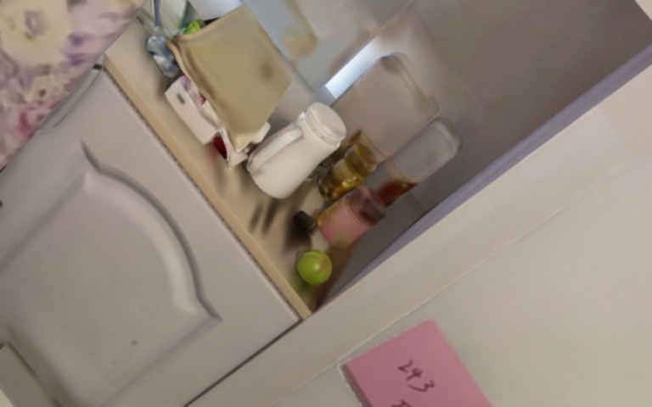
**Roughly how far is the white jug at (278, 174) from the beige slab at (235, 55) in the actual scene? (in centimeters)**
17.5 cm.

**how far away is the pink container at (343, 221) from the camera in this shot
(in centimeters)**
117.7 cm.

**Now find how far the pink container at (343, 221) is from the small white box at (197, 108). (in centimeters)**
24.4 cm.

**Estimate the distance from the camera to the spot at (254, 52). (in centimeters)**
121.7 cm.

